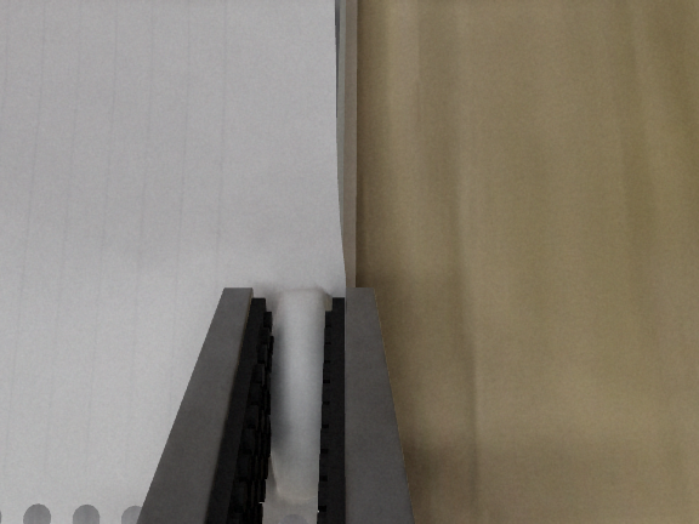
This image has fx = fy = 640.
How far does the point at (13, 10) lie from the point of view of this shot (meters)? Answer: Looks like 0.141 meters.
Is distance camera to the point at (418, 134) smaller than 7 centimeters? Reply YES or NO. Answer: NO.
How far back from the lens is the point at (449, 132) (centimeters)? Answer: Roughly 17.6 centimeters from the viewpoint.
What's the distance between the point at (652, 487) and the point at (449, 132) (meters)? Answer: About 0.103 meters, straight-line.
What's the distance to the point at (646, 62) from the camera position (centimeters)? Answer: The depth is 18.0 centimeters.
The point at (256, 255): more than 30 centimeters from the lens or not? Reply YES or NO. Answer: NO.
